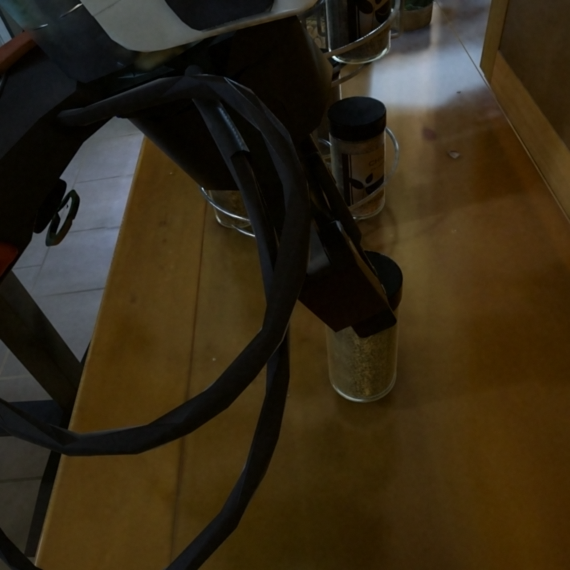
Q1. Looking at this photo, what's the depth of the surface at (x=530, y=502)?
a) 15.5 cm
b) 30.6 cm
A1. b) 30.6 cm

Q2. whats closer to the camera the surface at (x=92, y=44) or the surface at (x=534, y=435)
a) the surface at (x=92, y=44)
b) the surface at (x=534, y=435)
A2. a) the surface at (x=92, y=44)

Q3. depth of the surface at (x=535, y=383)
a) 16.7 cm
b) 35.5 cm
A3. b) 35.5 cm

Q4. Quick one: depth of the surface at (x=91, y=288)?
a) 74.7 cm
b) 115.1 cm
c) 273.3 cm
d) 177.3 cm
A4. d) 177.3 cm

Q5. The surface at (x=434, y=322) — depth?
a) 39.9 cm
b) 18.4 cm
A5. a) 39.9 cm

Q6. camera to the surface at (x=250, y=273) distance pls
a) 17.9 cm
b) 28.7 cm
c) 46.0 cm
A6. c) 46.0 cm

